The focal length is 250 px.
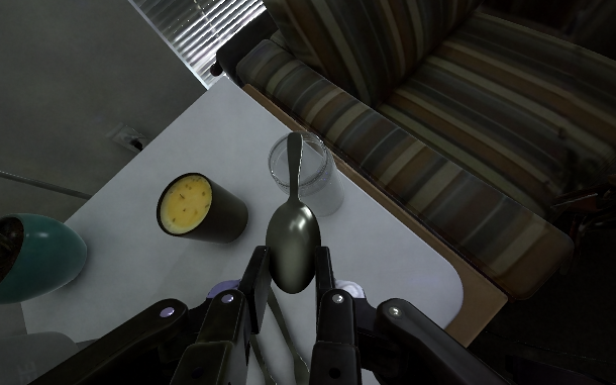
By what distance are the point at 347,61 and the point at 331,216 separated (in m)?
0.394

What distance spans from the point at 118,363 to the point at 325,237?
0.312 meters

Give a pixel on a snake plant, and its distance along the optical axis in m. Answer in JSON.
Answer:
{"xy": [35, 260], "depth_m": 0.387}

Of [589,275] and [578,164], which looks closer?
[578,164]

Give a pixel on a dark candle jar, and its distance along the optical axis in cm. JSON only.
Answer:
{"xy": [202, 217], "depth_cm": 32.3}

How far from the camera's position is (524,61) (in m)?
0.613

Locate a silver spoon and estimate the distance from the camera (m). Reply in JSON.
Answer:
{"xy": [296, 270], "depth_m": 0.125}

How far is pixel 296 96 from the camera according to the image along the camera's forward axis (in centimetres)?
53.0

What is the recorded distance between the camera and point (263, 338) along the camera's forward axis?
0.347 metres

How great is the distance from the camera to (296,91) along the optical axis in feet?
1.749

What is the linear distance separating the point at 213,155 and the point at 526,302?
3.472 feet

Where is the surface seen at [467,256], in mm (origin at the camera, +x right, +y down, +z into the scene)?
(242, 96, 372)

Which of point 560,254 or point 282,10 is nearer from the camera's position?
point 560,254

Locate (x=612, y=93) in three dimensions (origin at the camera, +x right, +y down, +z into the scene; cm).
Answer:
(69.2, -22.5, 54.5)

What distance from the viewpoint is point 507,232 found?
0.353 metres

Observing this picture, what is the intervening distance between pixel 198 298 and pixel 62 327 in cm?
27.2

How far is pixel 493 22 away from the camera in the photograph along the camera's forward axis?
67.5 centimetres

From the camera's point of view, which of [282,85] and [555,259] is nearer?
[555,259]

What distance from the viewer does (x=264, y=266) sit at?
0.379 ft

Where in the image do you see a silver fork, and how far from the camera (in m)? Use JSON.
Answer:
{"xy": [301, 365], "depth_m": 0.311}

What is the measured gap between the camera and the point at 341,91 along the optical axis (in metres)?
0.514
